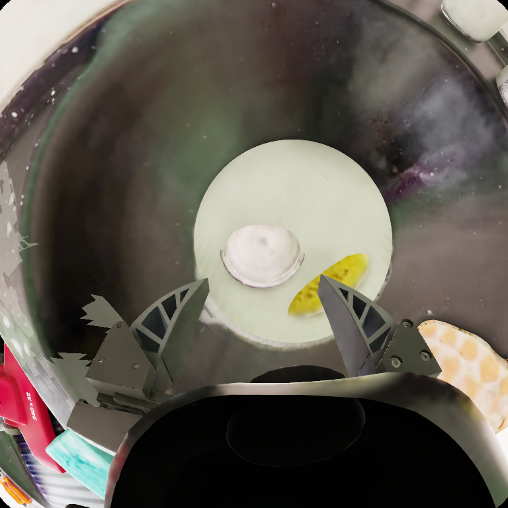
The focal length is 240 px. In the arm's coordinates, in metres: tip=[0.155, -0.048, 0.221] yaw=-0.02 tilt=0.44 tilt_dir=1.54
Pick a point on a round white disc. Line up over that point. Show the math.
Round white disc: at (246, 247)
Where the gripper would land: (259, 263)
Error right in the image ≈ -0.014 m
Error up in the image ≈ 0.018 m
Image right, in the arm's axes = (cos(yaw), sin(yaw)) = (cos(-0.02), sin(-0.02)) = (1.000, -0.020)
Image up, in the arm's axes = (-sin(yaw), cos(yaw)) = (0.020, 1.000)
Move = error right × image right + error up × image up = -0.014 × (1.000, -0.020) + 0.018 × (0.020, 1.000) = (-0.014, 0.018) m
Target = tip + move = (0.155, -0.048) + (-0.014, 0.018) = (0.141, -0.030) m
Distance to move = √((-0.014)² + 0.018²) = 0.023 m
Lined up to begin with (within 0.02 m)? 0.023 ≥ 0.02, so no
